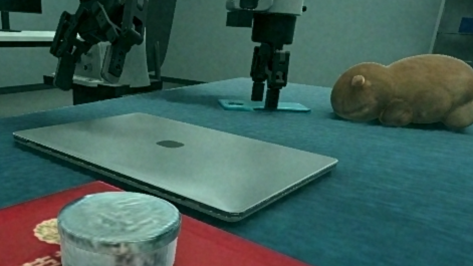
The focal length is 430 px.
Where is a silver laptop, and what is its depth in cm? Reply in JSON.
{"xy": [246, 170], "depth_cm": 40.7}
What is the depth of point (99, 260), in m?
0.21
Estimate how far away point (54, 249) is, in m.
0.26
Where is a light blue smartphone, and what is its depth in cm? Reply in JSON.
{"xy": [238, 104], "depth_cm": 78.8}
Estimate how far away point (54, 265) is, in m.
0.24
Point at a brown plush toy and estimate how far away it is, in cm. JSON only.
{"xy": [448, 85], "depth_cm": 69.0}
